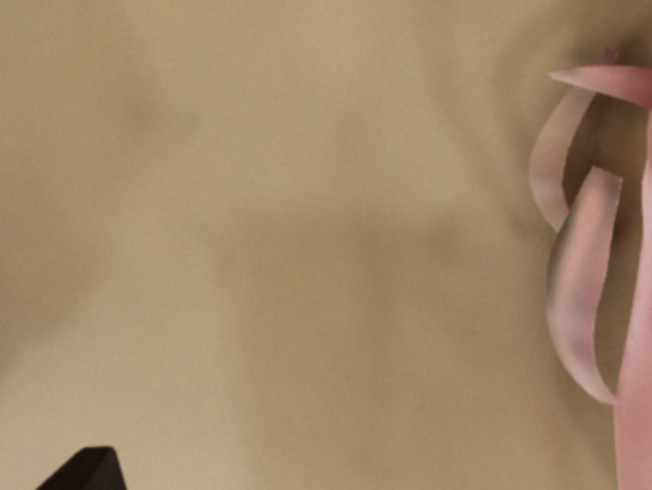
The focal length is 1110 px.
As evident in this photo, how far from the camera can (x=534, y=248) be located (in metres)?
0.164

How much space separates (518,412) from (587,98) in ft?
0.185

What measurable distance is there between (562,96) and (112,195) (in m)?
0.081

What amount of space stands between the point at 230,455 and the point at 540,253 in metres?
0.075

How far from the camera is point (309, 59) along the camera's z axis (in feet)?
0.551

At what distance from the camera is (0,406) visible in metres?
0.227

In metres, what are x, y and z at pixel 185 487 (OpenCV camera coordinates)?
(-0.026, 0.045, 0.215)

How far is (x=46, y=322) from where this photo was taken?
0.213 meters

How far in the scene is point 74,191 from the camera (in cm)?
19.7

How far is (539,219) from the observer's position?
16.2 cm

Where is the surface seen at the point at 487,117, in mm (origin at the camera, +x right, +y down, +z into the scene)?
(23, -19, 159)

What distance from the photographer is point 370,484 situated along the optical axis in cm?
19.6

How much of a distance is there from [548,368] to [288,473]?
0.183ft

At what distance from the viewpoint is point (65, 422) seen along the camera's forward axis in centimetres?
22.1

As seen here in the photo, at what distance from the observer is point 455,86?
0.159 metres

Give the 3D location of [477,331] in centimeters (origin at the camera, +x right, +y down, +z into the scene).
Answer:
(2.4, 1.4, 17.4)

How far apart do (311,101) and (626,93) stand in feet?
0.194
